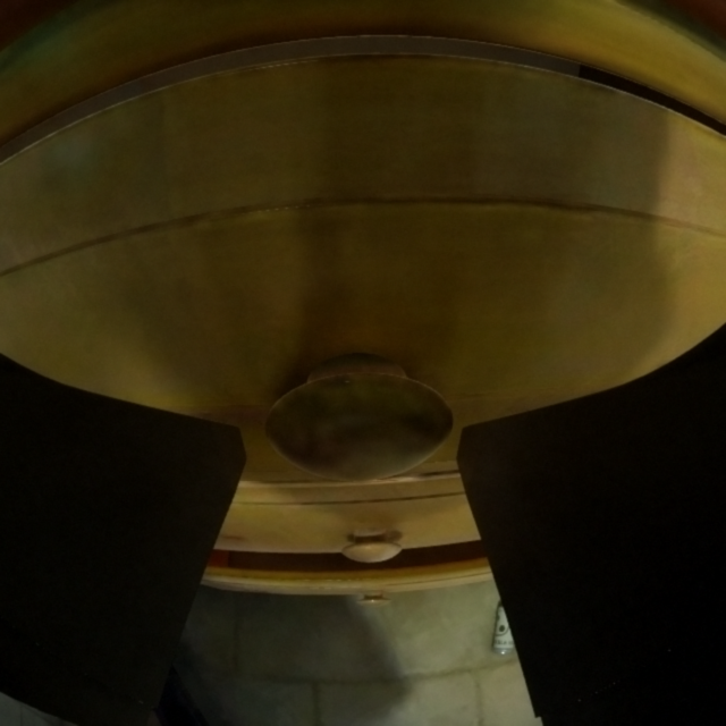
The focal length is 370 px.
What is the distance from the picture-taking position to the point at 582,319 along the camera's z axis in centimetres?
8.2

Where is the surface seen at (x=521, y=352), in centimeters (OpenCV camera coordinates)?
(4.2, -0.3, 9.1)

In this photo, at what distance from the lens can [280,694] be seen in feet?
1.576

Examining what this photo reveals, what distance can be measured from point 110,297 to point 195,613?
0.792 metres

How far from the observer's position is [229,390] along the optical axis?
0.097 m

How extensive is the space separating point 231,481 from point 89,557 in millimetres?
51

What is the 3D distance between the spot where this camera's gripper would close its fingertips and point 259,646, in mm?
724

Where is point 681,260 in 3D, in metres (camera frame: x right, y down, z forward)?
(0.082, -0.026, 0.067)

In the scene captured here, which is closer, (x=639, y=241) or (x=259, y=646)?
(x=639, y=241)

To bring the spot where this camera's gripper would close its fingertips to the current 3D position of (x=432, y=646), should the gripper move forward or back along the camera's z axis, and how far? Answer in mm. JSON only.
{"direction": "forward", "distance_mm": 449}

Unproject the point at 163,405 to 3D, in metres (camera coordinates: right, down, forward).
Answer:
(-0.061, 0.013, 0.101)

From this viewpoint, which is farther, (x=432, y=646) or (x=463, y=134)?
(x=432, y=646)

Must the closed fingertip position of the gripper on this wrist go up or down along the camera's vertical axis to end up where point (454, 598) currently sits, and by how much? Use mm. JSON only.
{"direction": "down", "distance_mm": 441}

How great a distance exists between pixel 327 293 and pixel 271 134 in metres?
0.033

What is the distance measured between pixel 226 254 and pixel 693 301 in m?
0.125

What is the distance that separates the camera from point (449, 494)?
214 millimetres

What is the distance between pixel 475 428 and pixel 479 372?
0.021 m

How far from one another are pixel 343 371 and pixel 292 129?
5.3 centimetres

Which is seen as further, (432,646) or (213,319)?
(432,646)

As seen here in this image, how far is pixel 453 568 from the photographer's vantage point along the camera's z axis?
1.168ft

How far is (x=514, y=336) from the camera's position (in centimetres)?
8.6

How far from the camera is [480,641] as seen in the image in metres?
0.539

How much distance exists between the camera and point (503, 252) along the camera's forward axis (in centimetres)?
6.7

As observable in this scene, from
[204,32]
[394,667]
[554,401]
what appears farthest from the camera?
[394,667]

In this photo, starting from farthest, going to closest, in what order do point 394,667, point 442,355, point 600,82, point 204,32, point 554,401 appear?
point 394,667, point 600,82, point 554,401, point 442,355, point 204,32

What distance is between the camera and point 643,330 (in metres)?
0.086

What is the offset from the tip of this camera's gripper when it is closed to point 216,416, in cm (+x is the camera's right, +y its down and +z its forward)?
(-4.2, -0.4, 1.2)
